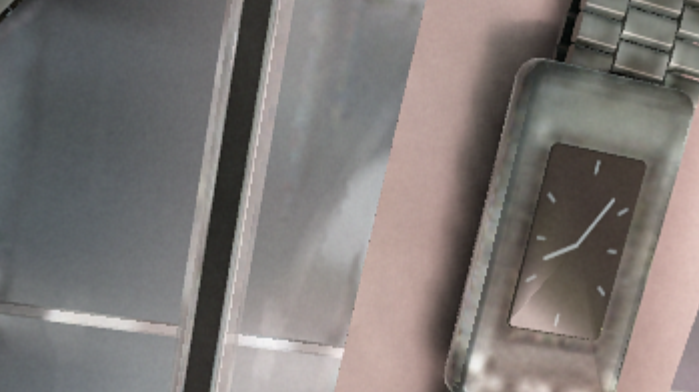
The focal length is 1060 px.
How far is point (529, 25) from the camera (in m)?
0.148
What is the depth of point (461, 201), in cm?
15.3
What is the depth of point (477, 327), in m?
0.146
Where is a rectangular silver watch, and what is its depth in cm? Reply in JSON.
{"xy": [521, 319], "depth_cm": 14.6}
